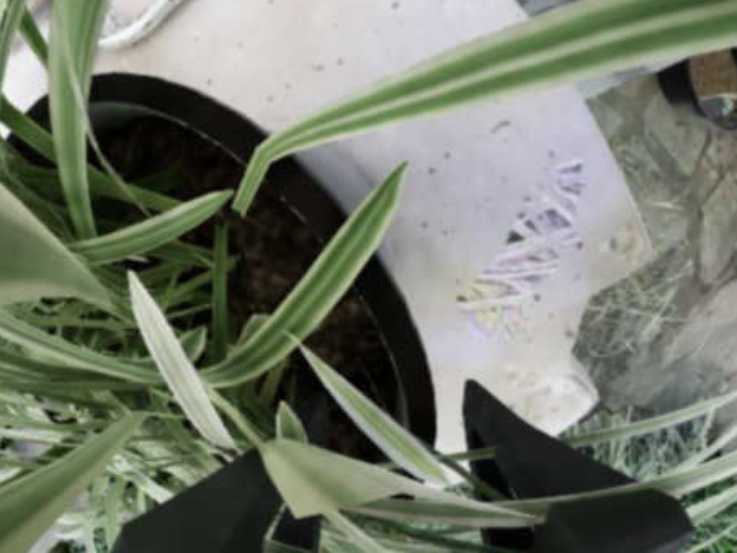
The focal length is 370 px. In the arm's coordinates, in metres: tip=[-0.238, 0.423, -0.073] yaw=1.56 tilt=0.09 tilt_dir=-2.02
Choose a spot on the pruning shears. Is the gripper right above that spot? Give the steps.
Pruning shears: at (157, 8)
Spot straight below the gripper: (397, 378)
Error right in the picture ~ -0.168 m
Error up in the picture ~ 0.188 m
Picture right, in the arm's axes = (cos(yaw), sin(yaw)) = (cos(1.56), sin(1.56)) = (0.011, 1.000)
Picture up, in the arm's axes = (-sin(yaw), cos(yaw)) = (-1.000, 0.011)
Move = error right * picture right + error up * picture up = -0.168 * (0.011, 1.000) + 0.188 * (-1.000, 0.011) = (-0.190, -0.166) m
Goal = tip + move = (-0.238, 0.423) + (-0.190, -0.166) = (-0.428, 0.257) m
Distance to move = sqrt((-0.190)**2 + (-0.166)**2) = 0.252 m
Lined up (within 0.02 m)? 0.252 >= 0.02, so no
